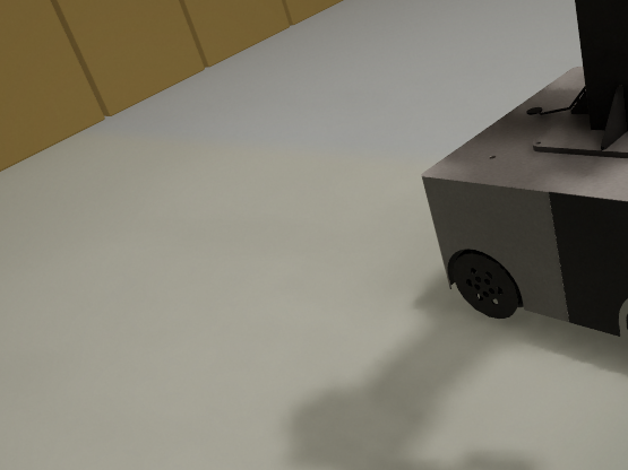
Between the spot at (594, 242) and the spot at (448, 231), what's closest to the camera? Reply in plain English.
Between the spot at (594, 242) and the spot at (448, 231), the one that comes first in depth is the spot at (594, 242).
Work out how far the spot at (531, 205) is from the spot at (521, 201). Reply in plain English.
The spot at (531, 205) and the spot at (521, 201) are 18 millimetres apart.
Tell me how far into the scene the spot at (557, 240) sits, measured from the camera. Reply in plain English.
The camera depth at the spot at (557, 240) is 1052 millimetres.
